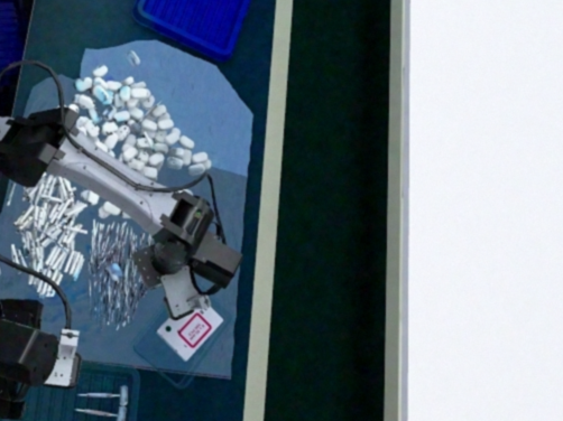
the point at 312,85 z-depth = 1.69 m
point-to-point distance the blue tray at pixel 177,6–the point at 267,220 = 0.48 m
depth of the blue tray at pixel 177,6 = 1.60 m
more distant: the point at 496,310 or the point at 267,220 = the point at 267,220
sensor-to-point at 243,250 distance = 1.49 m
the point at 350,305 depth estimate = 1.55 m
foreground pick, the point at 439,167 vs the point at 210,413 = the point at 439,167
